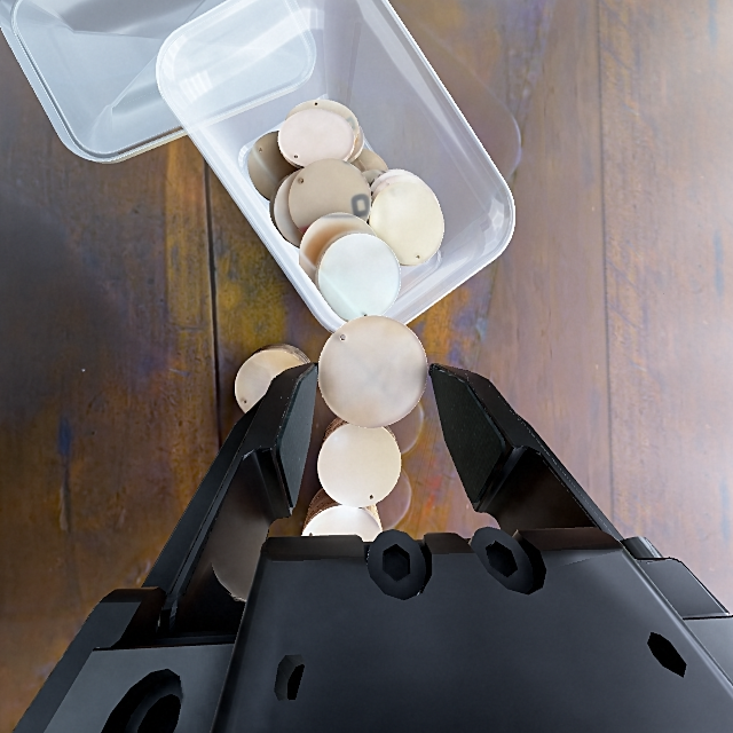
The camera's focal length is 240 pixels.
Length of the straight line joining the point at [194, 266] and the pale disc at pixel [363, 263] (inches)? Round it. 5 inches
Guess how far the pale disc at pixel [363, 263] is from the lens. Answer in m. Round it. 0.14 metres
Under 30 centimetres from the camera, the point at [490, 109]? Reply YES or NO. YES
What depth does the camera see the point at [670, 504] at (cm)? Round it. 19 centimetres
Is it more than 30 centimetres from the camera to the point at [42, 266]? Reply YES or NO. NO
